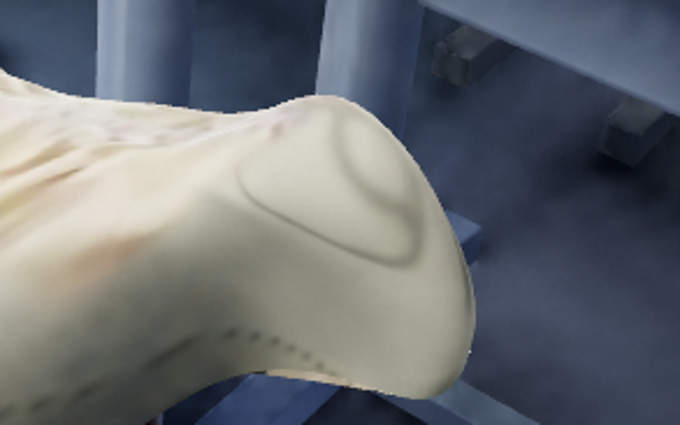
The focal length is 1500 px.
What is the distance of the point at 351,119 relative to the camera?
74.8 centimetres

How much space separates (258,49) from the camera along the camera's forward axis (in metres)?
1.81

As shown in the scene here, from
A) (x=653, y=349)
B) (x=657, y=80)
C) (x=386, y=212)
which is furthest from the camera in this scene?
(x=653, y=349)

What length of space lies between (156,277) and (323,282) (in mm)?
96

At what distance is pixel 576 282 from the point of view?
5.025ft

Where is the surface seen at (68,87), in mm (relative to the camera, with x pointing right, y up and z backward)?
(-310, 143, -1704)

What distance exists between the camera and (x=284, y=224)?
2.326ft

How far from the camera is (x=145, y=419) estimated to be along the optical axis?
0.75 m

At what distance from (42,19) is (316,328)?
44.67 inches

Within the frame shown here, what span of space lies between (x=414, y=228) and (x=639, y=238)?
892 millimetres

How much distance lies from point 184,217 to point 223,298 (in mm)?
62

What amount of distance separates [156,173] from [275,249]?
0.07 meters

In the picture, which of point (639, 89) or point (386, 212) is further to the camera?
point (639, 89)

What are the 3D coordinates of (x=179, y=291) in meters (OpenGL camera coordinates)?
(-0.076, -0.037, -0.708)

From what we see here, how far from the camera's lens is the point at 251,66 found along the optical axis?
178.3 centimetres

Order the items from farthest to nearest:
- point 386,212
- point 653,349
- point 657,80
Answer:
point 653,349 → point 657,80 → point 386,212

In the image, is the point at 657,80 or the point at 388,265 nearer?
the point at 388,265

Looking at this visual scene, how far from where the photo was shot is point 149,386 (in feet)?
2.41

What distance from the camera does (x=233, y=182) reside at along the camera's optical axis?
27.41 inches

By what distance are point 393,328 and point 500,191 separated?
892mm

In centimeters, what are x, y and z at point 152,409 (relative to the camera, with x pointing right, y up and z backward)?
(-9.4, -9.9, -75.3)

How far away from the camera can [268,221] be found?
2.316ft
